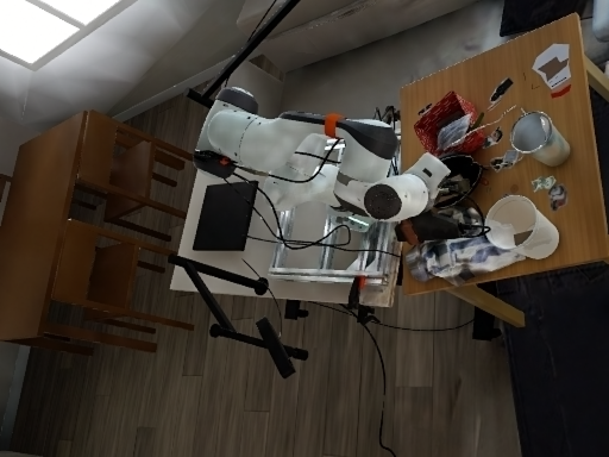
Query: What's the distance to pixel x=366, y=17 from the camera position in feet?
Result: Around 9.2 ft.
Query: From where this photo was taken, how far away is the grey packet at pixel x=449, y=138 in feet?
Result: It's 5.2 ft away.
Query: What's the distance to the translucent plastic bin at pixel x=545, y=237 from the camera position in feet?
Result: 4.5 ft or so.
